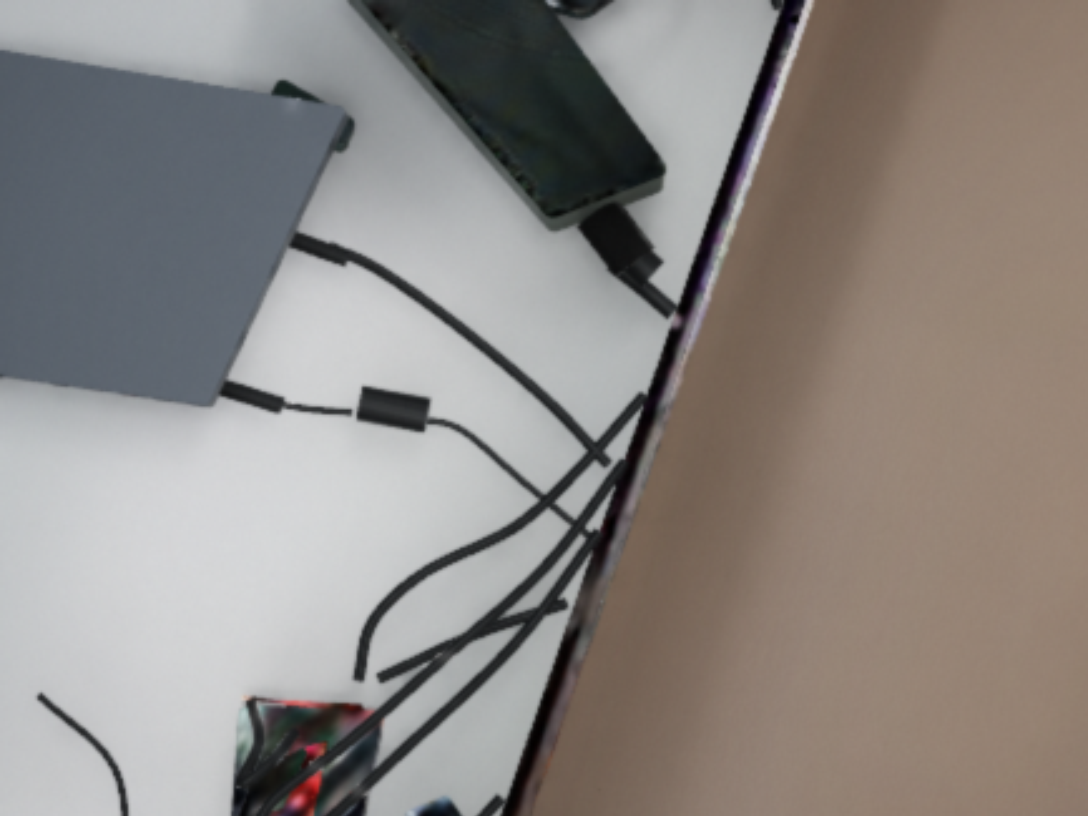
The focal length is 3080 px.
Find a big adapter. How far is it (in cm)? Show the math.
Pixel: (501, 106)
Endpoints: (475, 147), (582, 52)
Size in pixels = √((582 - 475)² + (147 - 52)²) = 143 px
Actual size ≈ 6.8 cm
Distance from the camera = focal length × actual size / size in pixels = 3080 × 6.8 / 143 = 146.5 cm
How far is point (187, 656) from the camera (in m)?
1.42
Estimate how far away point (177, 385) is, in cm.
141.2
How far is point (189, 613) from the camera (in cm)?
142.5
